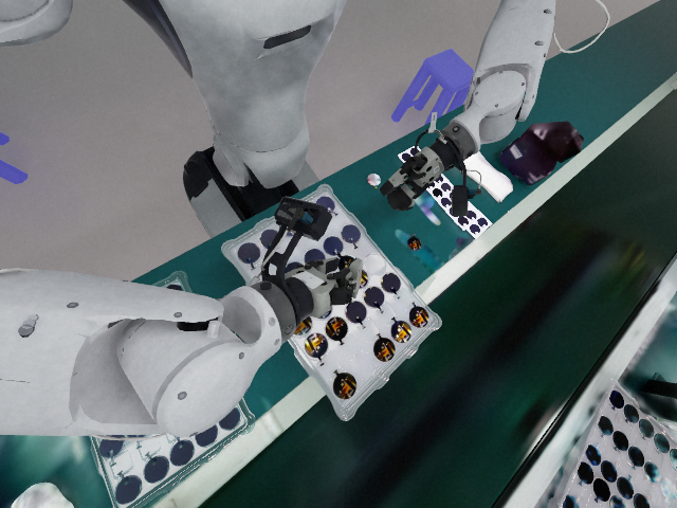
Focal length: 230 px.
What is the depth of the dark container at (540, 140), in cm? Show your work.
True size ≈ 15.3 cm
Edges: (525, 130), (555, 165)
Apparent size = sqrt((555 - 525)^2 + (165 - 130)^2) = 46 px
Depth = focal length * true size / apparent size = 230 * 15.3 / 46 = 76.5 cm
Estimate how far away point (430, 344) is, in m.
0.641
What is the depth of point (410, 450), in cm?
55.8
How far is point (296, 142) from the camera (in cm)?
57.7
